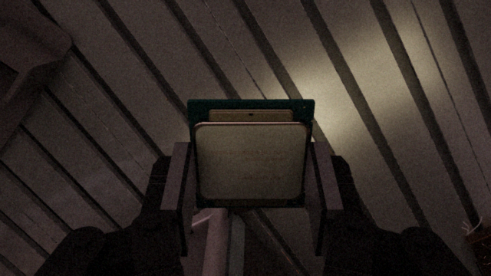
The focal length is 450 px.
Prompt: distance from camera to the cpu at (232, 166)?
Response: 6.7 in

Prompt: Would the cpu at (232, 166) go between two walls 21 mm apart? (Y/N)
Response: N

